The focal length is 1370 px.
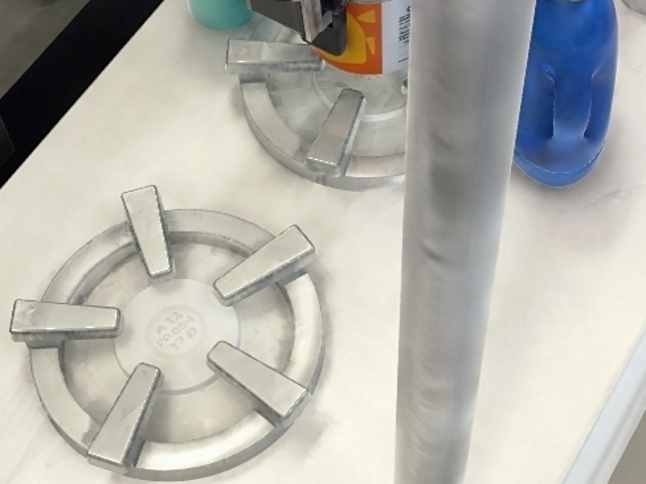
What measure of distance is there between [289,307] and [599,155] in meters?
0.164

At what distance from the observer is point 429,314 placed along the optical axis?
36.5cm

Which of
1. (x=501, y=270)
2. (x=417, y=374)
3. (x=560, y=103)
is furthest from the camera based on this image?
(x=501, y=270)

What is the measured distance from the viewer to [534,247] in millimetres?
638

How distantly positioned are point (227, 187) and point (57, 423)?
0.472 ft

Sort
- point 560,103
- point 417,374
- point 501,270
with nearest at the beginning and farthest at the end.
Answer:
point 417,374, point 560,103, point 501,270

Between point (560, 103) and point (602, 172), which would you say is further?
point (602, 172)

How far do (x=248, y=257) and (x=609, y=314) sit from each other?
0.540 feet

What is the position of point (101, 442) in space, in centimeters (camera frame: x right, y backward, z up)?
(-9.2, -57.0, -8.3)

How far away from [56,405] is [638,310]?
0.262m

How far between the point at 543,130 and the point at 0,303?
26.2cm

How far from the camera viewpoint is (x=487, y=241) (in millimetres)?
337

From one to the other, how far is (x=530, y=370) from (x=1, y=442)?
233 millimetres

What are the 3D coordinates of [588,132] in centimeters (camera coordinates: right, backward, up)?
(12.2, -62.6, 5.0)

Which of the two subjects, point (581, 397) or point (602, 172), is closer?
point (581, 397)

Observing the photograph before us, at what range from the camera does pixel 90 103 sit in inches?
27.36

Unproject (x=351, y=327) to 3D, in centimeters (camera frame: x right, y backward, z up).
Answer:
(1.3, -62.1, -3.9)

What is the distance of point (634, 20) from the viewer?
0.706 m

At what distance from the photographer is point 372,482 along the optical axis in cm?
58.3

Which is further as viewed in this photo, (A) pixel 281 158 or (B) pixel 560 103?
(A) pixel 281 158

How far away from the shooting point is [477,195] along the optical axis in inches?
12.44

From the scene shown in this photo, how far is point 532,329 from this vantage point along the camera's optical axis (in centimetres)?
61.6

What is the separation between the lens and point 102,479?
1.934ft
